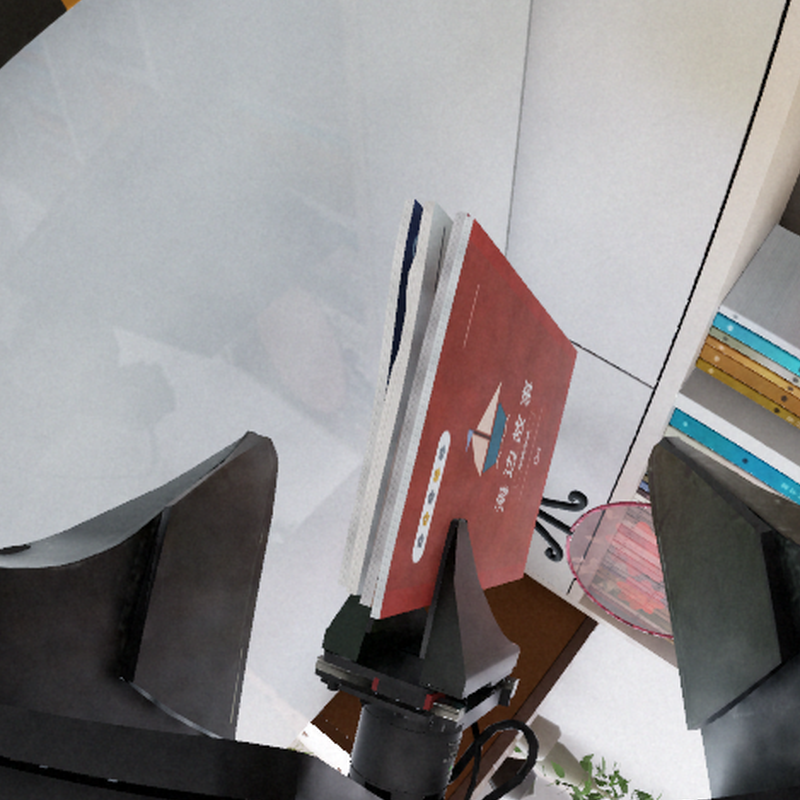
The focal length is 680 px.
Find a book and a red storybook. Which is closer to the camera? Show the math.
Book: pixel (444, 278), depth ~ 26.7 cm
Red storybook: pixel (463, 422), depth ~ 29.7 cm
Depths: 26.7 < 29.7
Closer to the camera: book
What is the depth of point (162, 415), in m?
0.343
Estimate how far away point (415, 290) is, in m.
0.266
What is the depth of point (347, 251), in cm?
40.2
